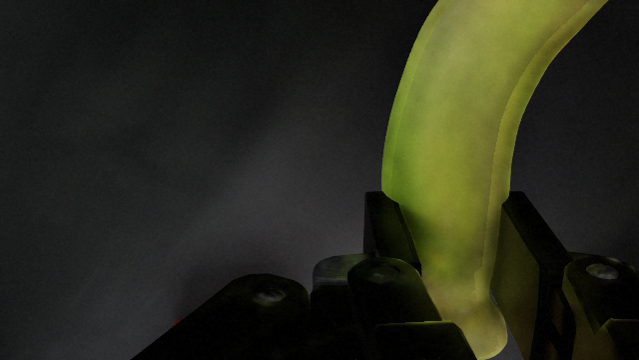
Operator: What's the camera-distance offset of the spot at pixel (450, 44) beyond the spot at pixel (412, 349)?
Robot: ~2.3 inches.
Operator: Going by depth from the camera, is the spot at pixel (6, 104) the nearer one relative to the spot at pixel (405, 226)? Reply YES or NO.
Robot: NO.
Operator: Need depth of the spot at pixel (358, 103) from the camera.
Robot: ~10.0 inches.
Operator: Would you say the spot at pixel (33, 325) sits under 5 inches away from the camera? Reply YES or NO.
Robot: NO.
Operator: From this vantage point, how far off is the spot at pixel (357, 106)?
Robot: ~10.0 inches.
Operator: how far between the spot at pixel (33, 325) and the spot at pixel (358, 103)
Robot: ~5.4 inches.
